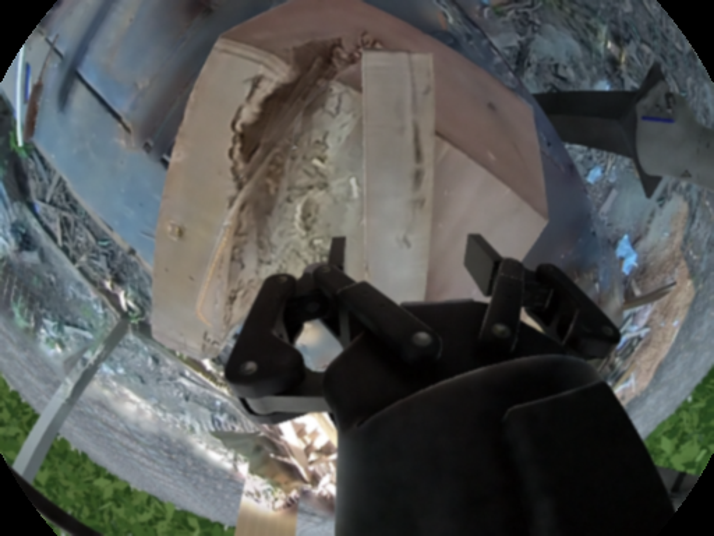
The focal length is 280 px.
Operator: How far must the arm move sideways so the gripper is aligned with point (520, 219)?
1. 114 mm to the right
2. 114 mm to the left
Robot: 1
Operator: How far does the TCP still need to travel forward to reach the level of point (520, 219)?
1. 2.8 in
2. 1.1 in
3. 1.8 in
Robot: 3
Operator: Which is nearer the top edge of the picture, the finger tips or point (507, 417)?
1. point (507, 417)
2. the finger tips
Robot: 2
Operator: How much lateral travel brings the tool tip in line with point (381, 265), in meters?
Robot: 0.012 m to the left
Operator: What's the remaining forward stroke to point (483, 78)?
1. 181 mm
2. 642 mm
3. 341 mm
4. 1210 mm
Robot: 1
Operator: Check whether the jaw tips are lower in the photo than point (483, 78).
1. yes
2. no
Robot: 1
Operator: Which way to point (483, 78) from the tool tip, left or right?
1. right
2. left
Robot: 1
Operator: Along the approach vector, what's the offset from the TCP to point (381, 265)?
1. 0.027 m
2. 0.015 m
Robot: 1
